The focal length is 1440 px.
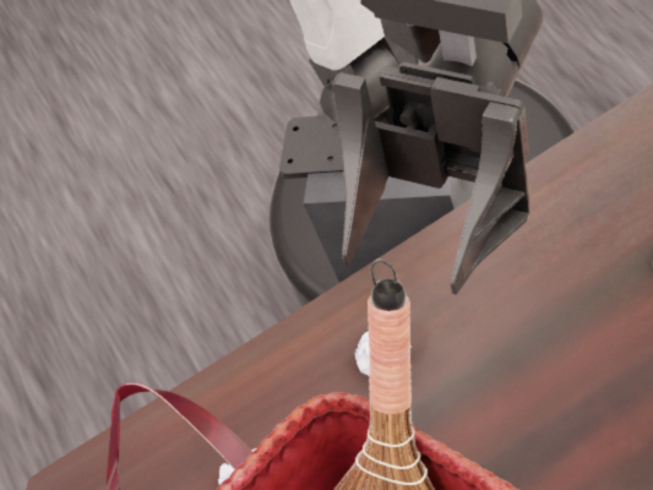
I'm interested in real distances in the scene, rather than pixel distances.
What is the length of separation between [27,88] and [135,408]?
2.445ft

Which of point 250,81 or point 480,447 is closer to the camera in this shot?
point 480,447

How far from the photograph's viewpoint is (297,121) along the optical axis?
1.407 metres

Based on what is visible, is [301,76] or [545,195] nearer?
[545,195]

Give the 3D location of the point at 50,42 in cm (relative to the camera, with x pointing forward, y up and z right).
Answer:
(266.5, 37.4, -50.9)

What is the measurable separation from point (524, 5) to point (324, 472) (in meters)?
0.363

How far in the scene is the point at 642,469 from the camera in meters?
1.106

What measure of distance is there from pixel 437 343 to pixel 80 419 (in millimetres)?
1064

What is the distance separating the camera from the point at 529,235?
49.56 inches

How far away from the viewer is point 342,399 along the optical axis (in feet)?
3.287

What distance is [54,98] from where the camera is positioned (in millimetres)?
2576

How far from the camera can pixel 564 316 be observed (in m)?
1.203

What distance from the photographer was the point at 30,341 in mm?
2272

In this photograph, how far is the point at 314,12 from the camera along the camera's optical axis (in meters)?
1.206

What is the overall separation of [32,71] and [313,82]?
1.808 feet

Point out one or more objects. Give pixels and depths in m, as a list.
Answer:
- broom (380, 466): 0.967 m

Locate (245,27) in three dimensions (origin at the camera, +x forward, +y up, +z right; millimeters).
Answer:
(2554, 386, -143)

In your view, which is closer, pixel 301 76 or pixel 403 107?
pixel 403 107
